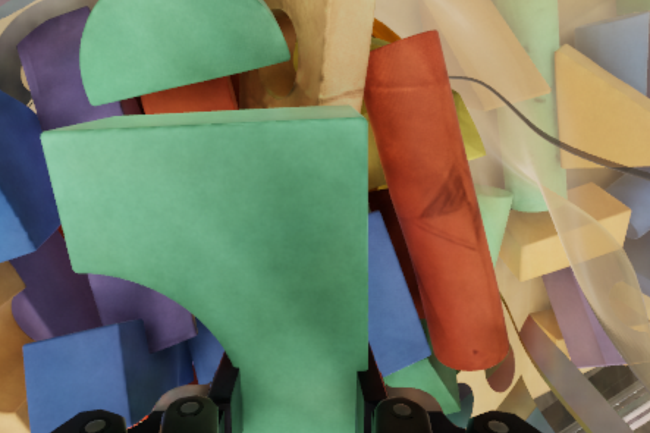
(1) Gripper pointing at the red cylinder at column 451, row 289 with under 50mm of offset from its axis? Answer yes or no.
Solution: no
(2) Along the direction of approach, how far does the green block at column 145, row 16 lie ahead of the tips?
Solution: 3.0cm
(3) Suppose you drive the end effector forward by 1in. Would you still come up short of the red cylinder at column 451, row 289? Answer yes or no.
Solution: yes
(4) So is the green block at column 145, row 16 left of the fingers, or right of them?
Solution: left
